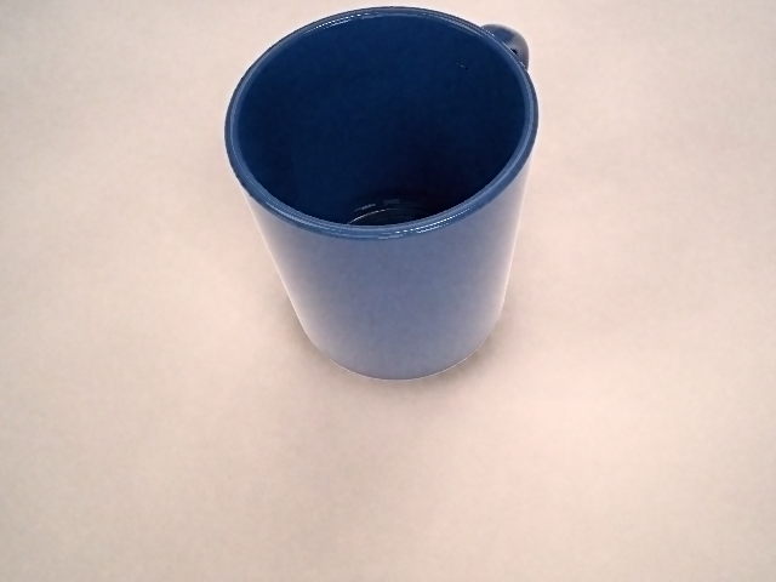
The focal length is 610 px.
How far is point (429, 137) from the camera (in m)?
0.212
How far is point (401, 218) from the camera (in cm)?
24.6
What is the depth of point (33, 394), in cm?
22.7
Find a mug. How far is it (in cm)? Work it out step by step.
Position in the image: (412, 119)
Endpoints: (334, 362), (404, 6)
Span in the image = √((404 − 334)² + (362 − 6)²) = 363 px
True span ≈ 11.1 cm
Distance = focal length × true span / span in the image = 610 × 11.1 / 363 = 18.7 cm
